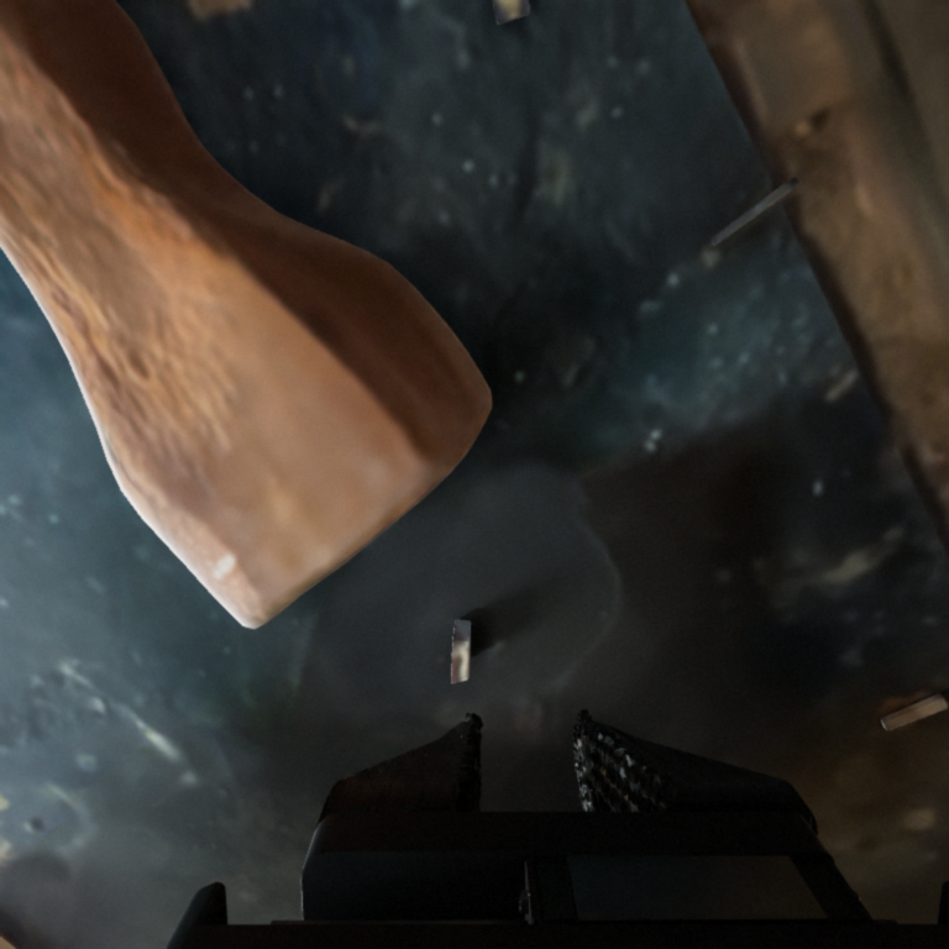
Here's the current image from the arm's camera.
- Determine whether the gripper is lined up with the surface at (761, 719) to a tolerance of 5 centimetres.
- no
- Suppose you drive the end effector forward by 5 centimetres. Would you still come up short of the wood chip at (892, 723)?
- yes
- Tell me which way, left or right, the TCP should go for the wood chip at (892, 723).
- right
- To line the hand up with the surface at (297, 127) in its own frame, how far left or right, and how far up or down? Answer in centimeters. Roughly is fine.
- 6 centimetres to the left, 16 centimetres up
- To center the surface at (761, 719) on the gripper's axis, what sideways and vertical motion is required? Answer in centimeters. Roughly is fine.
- 9 centimetres to the right, 4 centimetres down
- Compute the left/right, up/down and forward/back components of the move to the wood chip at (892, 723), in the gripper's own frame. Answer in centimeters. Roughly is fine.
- 14 centimetres to the right, 3 centimetres down, 7 centimetres forward
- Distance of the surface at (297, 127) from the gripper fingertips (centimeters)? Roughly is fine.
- 18 centimetres
